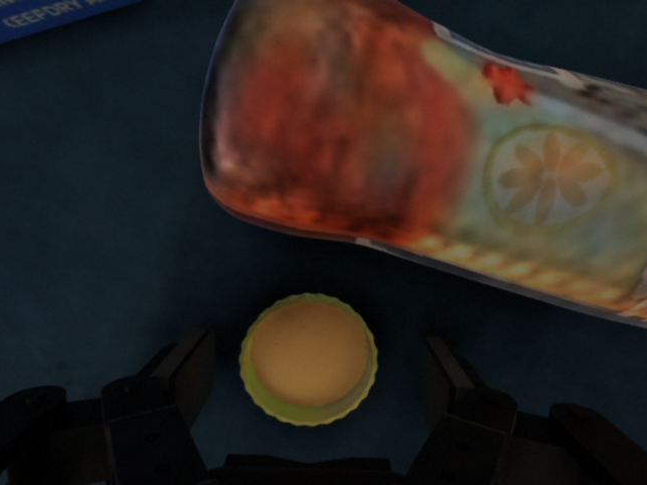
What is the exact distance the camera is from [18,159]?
0.481 ft

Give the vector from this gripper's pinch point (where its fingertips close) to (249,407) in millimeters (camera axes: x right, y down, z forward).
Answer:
(-25, 22, 14)

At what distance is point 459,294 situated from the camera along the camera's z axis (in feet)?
0.505

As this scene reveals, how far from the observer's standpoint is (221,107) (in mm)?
85

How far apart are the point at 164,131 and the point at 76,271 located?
0.193 feet

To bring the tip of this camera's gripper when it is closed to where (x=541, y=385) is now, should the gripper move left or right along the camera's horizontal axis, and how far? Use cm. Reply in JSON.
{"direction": "right", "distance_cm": 8.6}

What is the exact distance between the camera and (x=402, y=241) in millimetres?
101

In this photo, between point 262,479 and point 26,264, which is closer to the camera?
point 262,479

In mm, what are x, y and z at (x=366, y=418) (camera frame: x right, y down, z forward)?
(17, 68, 162)

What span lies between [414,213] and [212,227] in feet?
0.270

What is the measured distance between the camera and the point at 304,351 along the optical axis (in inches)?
6.06

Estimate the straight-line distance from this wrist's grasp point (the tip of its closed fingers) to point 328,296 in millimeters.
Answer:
22

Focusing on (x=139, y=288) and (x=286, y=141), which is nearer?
(x=286, y=141)

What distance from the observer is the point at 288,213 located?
0.097 metres

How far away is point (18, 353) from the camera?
15.7cm

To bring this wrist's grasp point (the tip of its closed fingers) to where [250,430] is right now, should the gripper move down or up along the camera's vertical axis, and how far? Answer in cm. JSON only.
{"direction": "down", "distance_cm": 3.2}

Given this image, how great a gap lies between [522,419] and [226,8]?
14.9 cm

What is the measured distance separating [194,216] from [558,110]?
0.115m

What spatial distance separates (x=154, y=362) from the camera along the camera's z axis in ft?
0.411

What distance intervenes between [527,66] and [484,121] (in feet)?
0.076

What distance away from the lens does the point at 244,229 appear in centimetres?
15.0

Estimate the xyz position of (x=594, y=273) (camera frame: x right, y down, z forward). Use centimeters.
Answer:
(6.2, 0.7, 9.5)

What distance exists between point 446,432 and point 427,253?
0.041 meters

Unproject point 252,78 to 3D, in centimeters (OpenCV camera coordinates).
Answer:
(-1.4, -3.2, 8.2)

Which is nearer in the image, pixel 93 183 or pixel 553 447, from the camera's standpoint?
pixel 553 447
